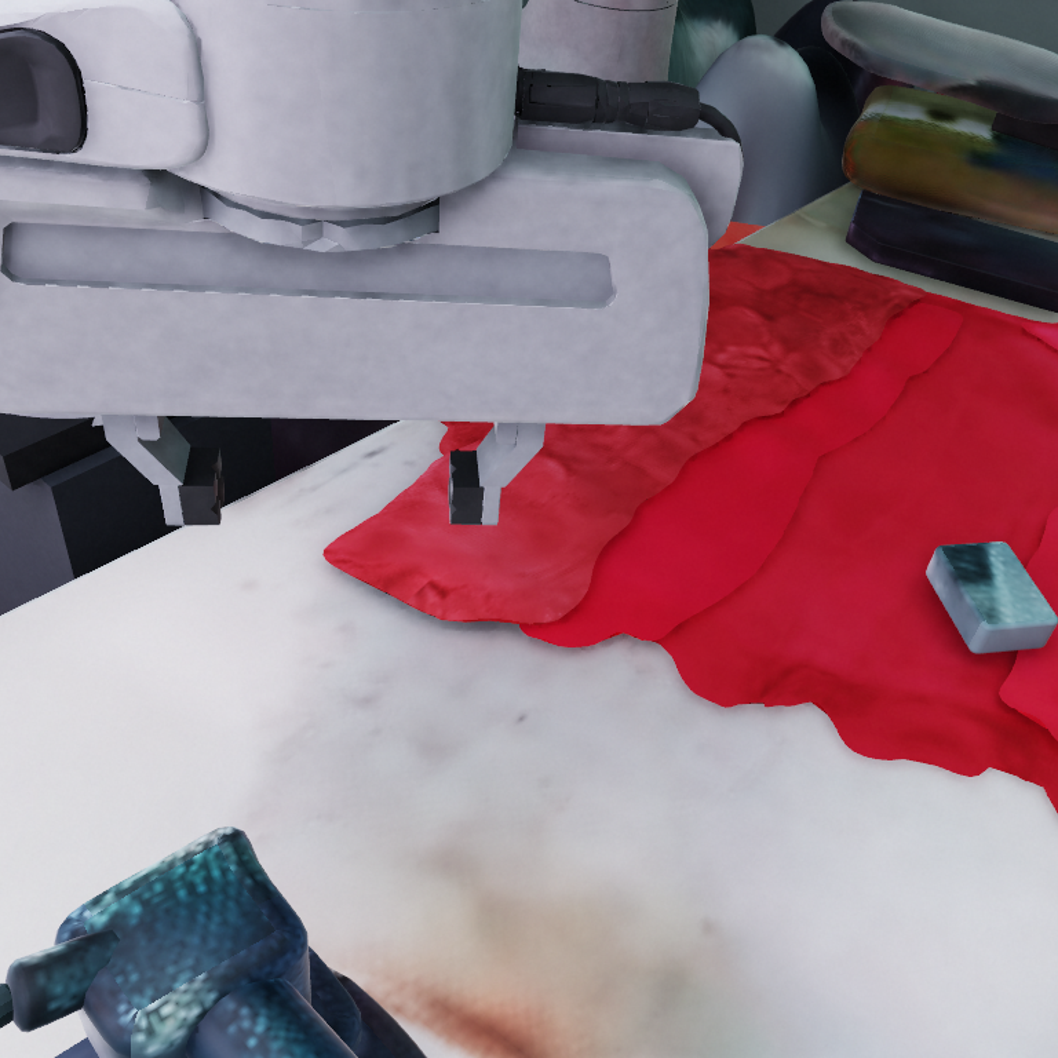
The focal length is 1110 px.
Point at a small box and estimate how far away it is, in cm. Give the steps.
Position in the image: (1014, 608)
Edges: (954, 544), (1024, 649)
Size in pixels = sqrt((1024 - 954)^2 + (649 - 544)^2) = 126 px
Real size ≈ 6.7 cm
Depth = focal length * real size / size in pixels = 1110 * 6.7 / 126 = 59.0 cm
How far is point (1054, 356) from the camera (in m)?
0.839
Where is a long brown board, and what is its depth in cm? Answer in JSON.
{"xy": [894, 120], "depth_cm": 105.6}
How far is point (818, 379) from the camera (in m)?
0.752
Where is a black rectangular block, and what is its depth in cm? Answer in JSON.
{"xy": [938, 250], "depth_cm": 90.9}
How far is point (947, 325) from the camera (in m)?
0.841
